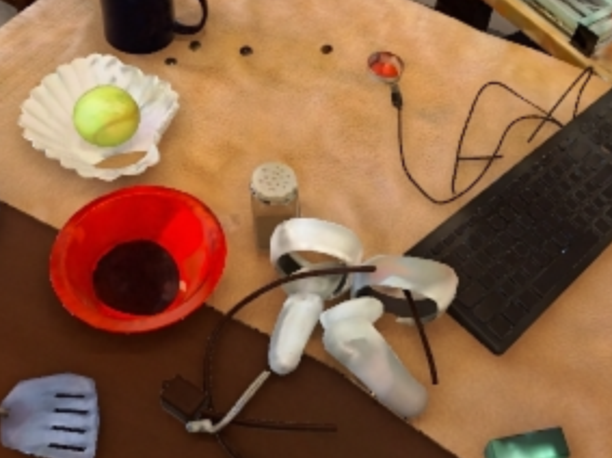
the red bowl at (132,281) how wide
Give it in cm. 14.4 centimeters
